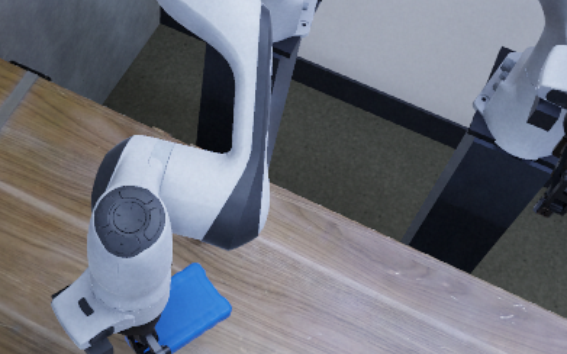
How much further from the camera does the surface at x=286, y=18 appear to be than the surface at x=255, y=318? 0.23 m
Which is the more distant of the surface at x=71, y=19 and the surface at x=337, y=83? The surface at x=337, y=83
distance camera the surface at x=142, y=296 0.87 m
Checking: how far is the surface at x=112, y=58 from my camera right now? 2.36 m
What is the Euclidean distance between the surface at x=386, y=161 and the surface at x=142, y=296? 1.67 m
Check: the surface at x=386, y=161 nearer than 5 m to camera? Yep
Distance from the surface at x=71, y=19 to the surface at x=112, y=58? 0.36 m
